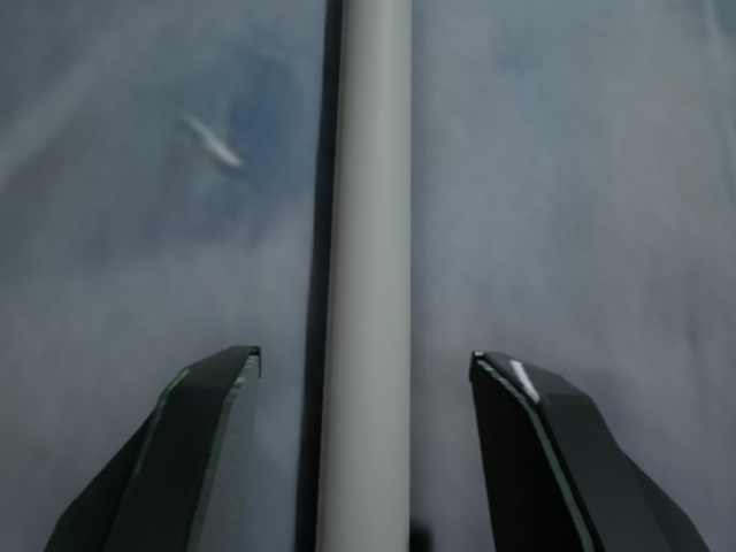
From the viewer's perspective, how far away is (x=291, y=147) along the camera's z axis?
14.6 cm

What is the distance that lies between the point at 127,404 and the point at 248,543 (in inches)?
1.38

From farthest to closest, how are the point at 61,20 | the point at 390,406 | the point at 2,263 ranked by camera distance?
the point at 61,20
the point at 2,263
the point at 390,406

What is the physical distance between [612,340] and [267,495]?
76 millimetres

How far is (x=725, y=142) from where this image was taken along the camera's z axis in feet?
0.503

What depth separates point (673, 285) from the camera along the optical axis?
0.140 meters

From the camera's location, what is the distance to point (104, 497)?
6.9cm

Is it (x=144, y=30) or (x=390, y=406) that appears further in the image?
(x=144, y=30)

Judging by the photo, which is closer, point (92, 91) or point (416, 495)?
point (416, 495)

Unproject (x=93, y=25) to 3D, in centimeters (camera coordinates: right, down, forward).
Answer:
(-6.6, -6.0, 15.5)

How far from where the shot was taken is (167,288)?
133 mm

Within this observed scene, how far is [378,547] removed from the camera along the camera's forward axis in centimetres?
10.3

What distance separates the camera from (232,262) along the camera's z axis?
0.136m

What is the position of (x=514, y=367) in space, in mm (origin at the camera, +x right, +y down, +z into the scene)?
(22, 13, 95)

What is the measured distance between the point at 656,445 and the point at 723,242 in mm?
50

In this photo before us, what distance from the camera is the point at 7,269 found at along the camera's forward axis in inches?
5.21

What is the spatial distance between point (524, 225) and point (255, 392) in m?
0.073
